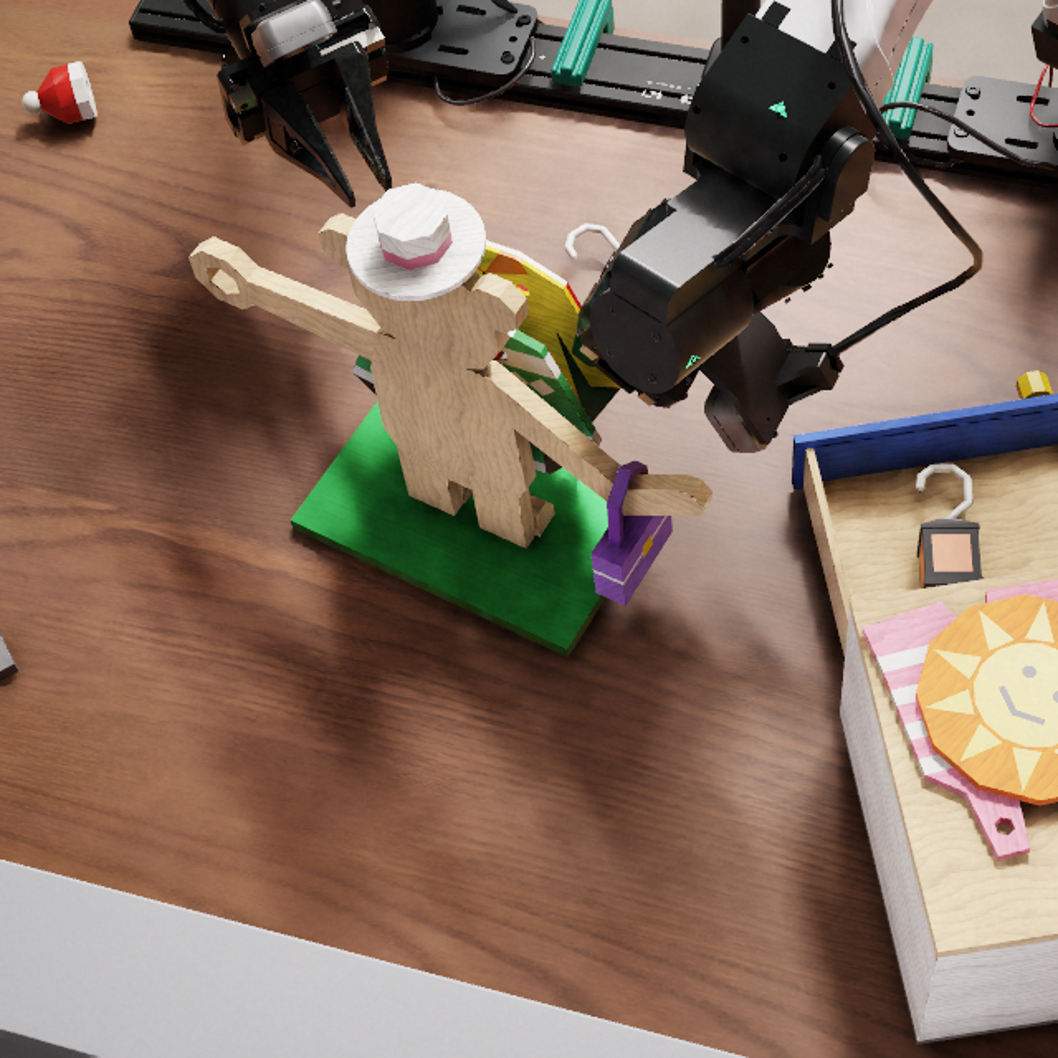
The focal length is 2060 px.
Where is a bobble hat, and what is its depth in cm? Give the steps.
Pixel: (78, 101)
Edge pixels: (21, 105), (90, 88)
Size in the image = √((90 − 21)² + (105 − 88)²) = 71 px
Physical size ≈ 5.3 cm
Distance = focal length × physical size ÷ size in the image = 2060 × 5.3 ÷ 71 = 153.8 cm
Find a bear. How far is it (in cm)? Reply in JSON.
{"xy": [493, 554], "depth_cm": 126.2}
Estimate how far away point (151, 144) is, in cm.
148.4
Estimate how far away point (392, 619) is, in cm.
125.6
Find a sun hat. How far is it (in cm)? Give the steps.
Pixel: (412, 243)
Edge pixels: (347, 242), (485, 242)
Size in the image = 485 − 347 = 138 px
Physical size ≈ 7.2 cm
Distance = focal length × physical size ÷ size in the image = 2060 × 7.2 ÷ 138 = 107.5 cm
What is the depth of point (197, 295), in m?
1.41
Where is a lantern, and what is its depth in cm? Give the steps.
Pixel: (951, 541)
Edge pixels: (921, 527), (978, 523)
Size in the image = √((978 − 921)² + (527 − 523)²) = 57 px
Physical size ≈ 3.3 cm
Distance = focal length × physical size ÷ size in the image = 2060 × 3.3 ÷ 57 = 119.3 cm
